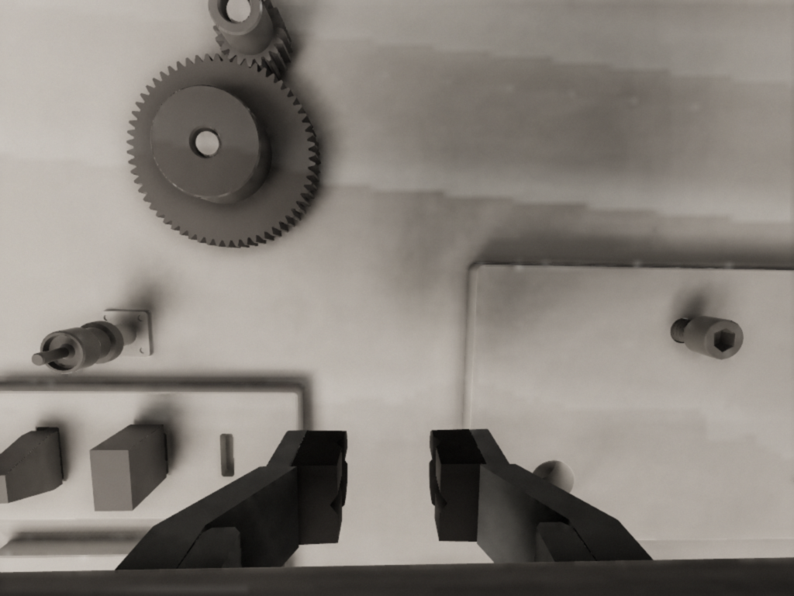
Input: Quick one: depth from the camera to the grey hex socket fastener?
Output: It's about 11.0 centimeters away.
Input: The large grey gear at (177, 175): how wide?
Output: Looks like 6.2 centimeters.
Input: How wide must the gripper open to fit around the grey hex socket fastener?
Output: roughly 1.3 centimeters
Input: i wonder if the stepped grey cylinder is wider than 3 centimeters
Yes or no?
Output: no
